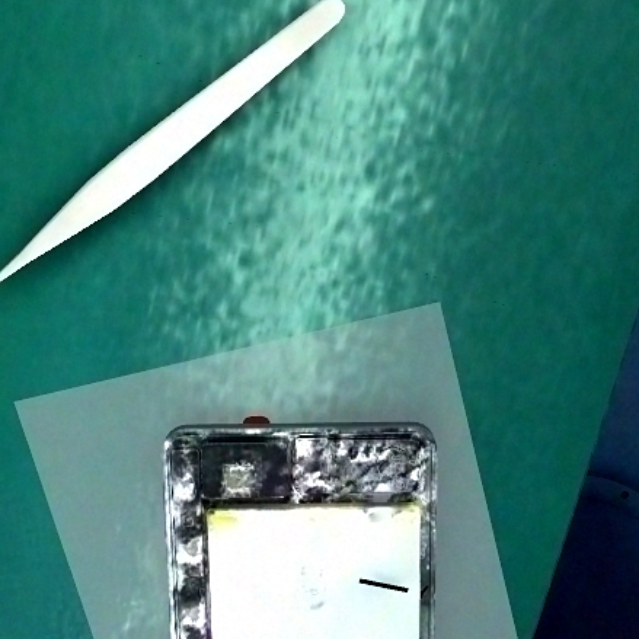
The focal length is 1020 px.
**Question:** From the camera, how far is point column 505, row 481?
A: 29.1 centimeters
B: 59.6 centimeters
**Answer:** A

**Question:** How far from the camera would you say the tweezers at column 217, row 106 is?
A: 49.2 centimeters
B: 26.1 centimeters
C: 13.9 centimeters
D: 7.4 centimeters
**Answer:** B

**Question:** What is the distance between the camera and point column 165, row 120?
A: 49.3 centimeters
B: 13.9 centimeters
C: 26.1 centimeters
D: 7.4 centimeters
**Answer:** C

**Question:** i need the depth for point column 139, row 12
A: 26.1 centimeters
B: 13.0 centimeters
**Answer:** A

**Question:** What's the depth to point column 377, row 42?
A: 26.2 centimeters
B: 9.6 centimeters
C: 15.9 centimeters
**Answer:** A

**Question:** So how far away from us is point column 232, row 237 in this picture?
A: 14.9 centimeters
B: 27.4 centimeters
C: 50.6 centimeters
**Answer:** B

**Question:** What's the distance from my viewpoint to point column 620, row 220?
A: 50.4 centimeters
B: 27.2 centimeters
**Answer:** B

**Question:** Report the depth value at point column 88, row 112.
A: 5.7 centimeters
B: 12.3 centimeters
C: 2.6 centimeters
D: 26.7 centimeters
**Answer:** D

